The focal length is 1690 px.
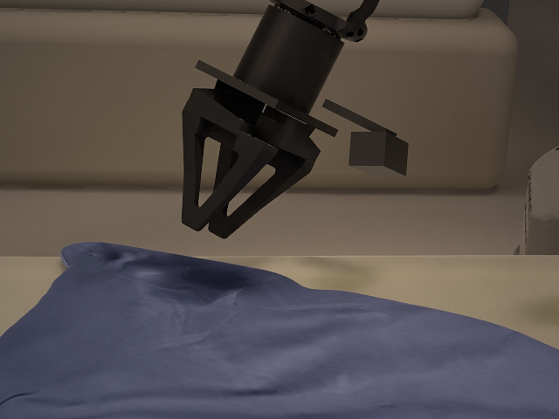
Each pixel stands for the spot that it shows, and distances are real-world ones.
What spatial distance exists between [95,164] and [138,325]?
5.507 ft

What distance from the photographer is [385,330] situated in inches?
41.56

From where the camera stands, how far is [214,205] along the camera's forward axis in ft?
3.62

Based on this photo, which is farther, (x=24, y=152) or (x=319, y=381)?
(x=24, y=152)

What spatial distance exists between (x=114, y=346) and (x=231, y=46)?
1.68 m

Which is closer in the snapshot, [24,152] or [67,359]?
[67,359]

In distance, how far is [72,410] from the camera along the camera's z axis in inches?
37.20

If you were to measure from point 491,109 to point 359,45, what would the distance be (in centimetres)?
24.8

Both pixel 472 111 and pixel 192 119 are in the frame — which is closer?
pixel 192 119

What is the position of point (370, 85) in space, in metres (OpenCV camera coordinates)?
(0.146, -0.200, 2.716)

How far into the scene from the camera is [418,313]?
3.553ft

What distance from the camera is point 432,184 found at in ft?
9.19

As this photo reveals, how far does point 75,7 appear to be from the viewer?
2.67m

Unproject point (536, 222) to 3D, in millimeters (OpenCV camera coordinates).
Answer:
(267, 13, 1756)

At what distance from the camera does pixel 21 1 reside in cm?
265.2

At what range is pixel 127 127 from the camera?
2.69 metres

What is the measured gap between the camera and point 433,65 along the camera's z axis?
271.7cm

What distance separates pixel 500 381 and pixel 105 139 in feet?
5.75

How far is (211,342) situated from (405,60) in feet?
5.66

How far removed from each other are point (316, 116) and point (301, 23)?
1.63 m

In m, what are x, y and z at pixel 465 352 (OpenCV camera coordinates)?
(0.114, 0.087, 1.036)

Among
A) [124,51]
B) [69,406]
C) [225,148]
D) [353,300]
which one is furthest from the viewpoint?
[124,51]

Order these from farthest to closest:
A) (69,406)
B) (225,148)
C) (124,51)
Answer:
1. (124,51)
2. (225,148)
3. (69,406)
